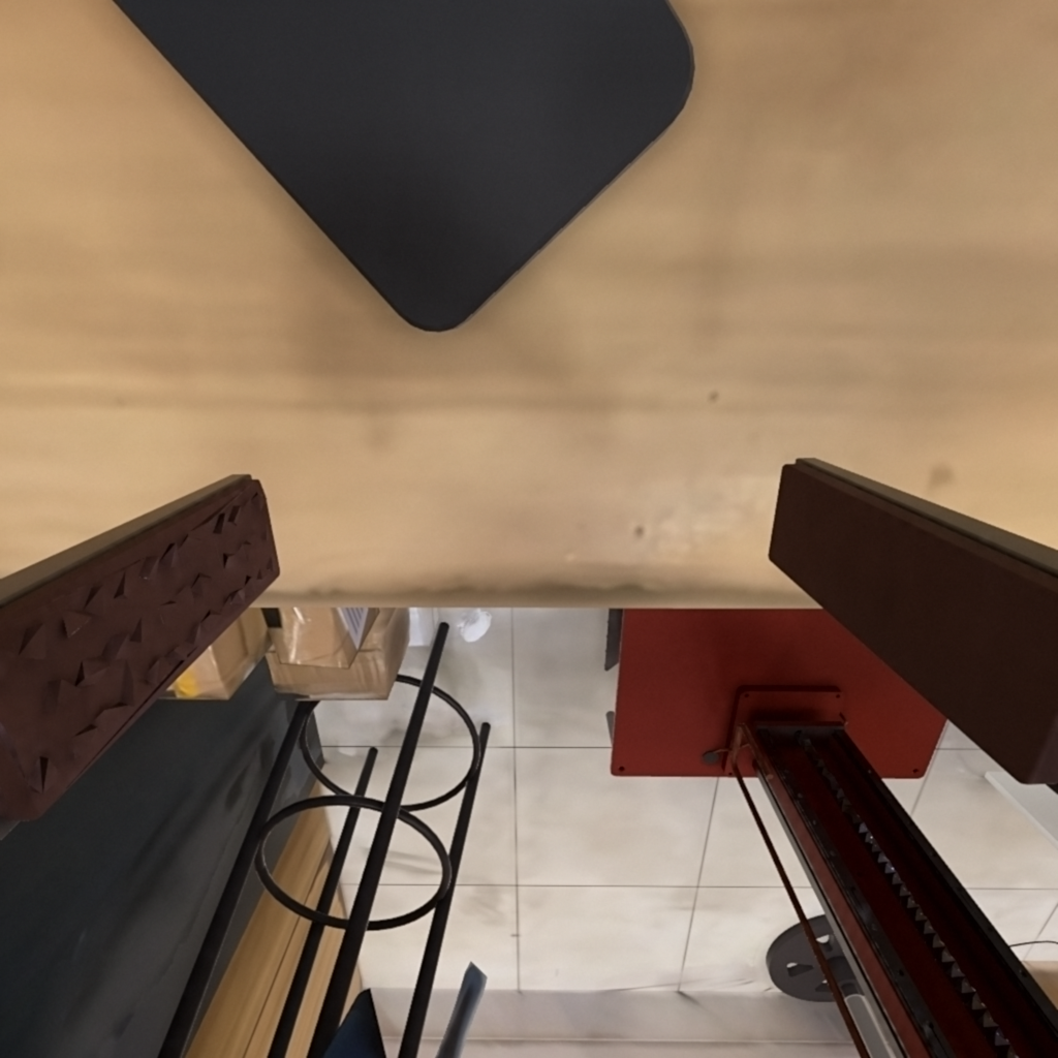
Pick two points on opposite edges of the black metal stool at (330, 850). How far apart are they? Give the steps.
True size ≈ 34.6 cm
Opposite edges: (251, 819), (452, 899)
Apparent size = √((452 − 251)² + (899 − 819)²) = 216 px
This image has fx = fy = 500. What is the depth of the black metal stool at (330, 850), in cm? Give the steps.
Distance from the camera = focal length × true size / apparent size = 500 × 34.6 / 216 = 80.1 cm
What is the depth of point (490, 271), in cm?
12.4
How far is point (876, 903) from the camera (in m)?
0.587
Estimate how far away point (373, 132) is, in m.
0.113
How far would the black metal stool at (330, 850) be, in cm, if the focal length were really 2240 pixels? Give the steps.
Distance from the camera = focal length × true size / apparent size = 2240 × 34.6 / 216 = 358.8 cm
